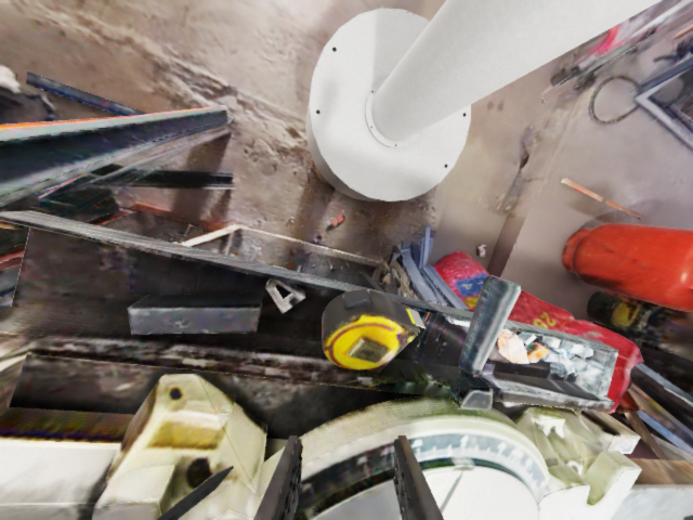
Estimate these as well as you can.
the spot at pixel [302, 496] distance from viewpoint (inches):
6.6
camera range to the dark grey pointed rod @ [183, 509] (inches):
5.4
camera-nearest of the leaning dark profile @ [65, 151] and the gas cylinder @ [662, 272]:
leaning dark profile
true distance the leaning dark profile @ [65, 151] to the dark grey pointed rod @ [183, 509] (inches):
17.9
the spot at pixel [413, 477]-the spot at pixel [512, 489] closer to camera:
spot at pixel [413, 477]
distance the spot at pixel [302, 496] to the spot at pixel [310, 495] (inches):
0.2
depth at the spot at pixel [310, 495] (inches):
6.6
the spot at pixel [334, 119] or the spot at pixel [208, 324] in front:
spot at pixel [208, 324]
